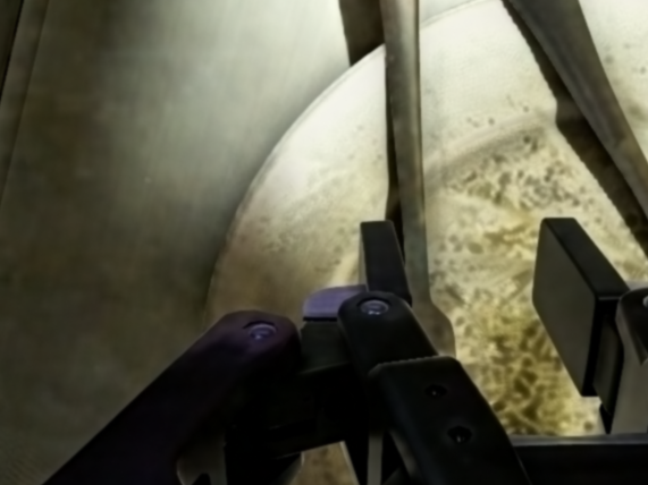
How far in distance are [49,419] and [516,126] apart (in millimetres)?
210

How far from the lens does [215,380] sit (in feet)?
0.350

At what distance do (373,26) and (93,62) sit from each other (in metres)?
0.103

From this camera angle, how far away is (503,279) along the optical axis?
28.1 centimetres

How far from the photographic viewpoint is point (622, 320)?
123mm

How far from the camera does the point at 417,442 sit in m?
0.087

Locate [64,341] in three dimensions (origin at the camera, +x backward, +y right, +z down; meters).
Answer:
(-0.301, -0.101, 0.039)

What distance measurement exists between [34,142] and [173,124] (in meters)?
0.052

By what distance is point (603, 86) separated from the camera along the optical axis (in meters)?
0.255

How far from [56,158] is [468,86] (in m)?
0.152

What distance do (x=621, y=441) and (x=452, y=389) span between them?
0.023m

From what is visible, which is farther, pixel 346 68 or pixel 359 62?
pixel 346 68

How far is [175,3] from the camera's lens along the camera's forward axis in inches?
11.06

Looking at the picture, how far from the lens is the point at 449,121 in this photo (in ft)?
0.871

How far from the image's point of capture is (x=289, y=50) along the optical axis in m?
0.283

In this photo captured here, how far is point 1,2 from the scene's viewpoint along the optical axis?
0.861 ft

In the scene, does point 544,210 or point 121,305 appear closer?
point 544,210

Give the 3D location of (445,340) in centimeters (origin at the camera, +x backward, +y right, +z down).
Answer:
(-28.2, 4.4, 3.6)

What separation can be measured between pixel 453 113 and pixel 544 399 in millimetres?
111

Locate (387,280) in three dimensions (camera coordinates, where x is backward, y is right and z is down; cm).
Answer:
(-14.0, 1.1, 0.7)
